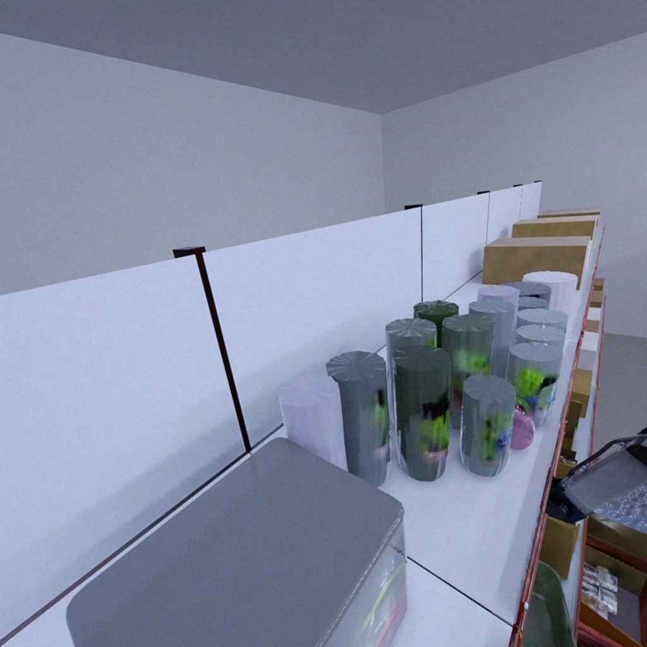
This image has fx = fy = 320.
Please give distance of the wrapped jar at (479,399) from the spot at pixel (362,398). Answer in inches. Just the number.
7.5
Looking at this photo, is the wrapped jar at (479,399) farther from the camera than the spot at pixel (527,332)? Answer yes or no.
No.
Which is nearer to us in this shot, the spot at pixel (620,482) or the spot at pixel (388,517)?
spot at pixel (388,517)
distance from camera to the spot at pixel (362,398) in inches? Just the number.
19.3
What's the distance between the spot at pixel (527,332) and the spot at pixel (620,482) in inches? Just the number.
12.1
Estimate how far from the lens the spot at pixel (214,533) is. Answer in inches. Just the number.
13.4
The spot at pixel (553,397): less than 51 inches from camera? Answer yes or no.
Yes.
